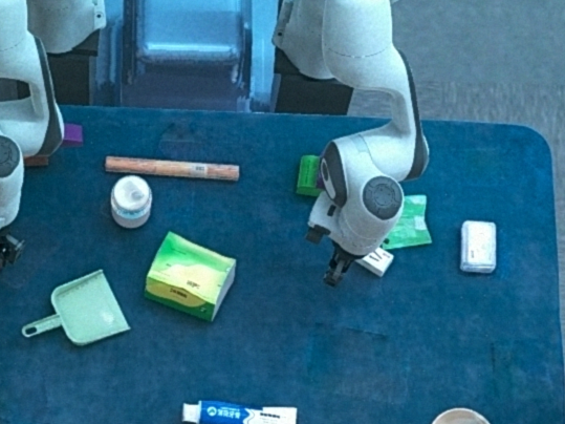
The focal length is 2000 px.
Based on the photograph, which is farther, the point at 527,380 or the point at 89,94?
the point at 89,94

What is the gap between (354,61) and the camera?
10.282ft

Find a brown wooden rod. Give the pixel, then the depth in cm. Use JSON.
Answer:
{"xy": [210, 170], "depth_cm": 366.0}

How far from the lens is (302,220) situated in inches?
144.36

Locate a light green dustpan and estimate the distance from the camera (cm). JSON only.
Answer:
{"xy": [88, 299], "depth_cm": 357.4}

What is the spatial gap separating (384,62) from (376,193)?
22.2cm

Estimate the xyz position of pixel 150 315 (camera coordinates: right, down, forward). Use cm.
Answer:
(-23.5, 18.4, 357.4)

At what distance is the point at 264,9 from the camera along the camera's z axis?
13.850ft

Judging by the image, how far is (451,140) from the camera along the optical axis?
12.316 ft

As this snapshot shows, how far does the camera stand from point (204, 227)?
364.6cm

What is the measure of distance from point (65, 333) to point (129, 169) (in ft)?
1.07

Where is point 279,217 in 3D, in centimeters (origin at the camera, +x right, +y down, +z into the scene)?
(-0.6, 1.1, 366.5)

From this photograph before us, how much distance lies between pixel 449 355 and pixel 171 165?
0.61 meters

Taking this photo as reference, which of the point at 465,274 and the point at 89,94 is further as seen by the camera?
the point at 89,94

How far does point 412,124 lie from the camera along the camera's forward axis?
329.1 centimetres

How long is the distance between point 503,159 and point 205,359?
687mm

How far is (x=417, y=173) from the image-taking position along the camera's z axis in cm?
334.1

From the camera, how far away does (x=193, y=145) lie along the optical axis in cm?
370.4
